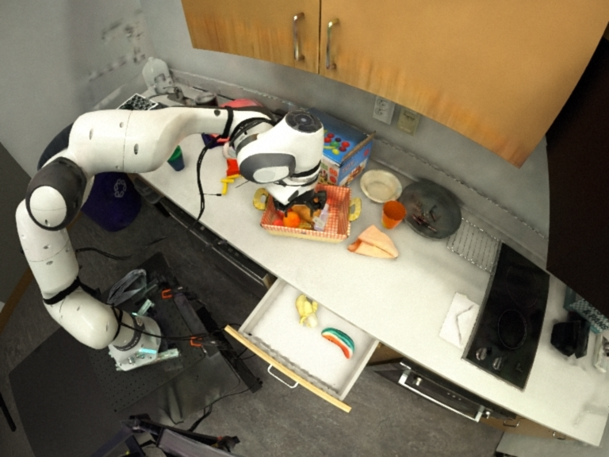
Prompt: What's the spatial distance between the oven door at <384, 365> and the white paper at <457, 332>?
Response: 39.4 cm

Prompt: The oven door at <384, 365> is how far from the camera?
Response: 98.6 cm

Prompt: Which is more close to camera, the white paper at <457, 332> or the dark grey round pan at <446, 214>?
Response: The white paper

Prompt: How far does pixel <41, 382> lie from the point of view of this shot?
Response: 64.8 cm

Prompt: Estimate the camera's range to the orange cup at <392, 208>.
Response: 89.0 cm

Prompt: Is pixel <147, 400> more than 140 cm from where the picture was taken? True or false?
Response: False

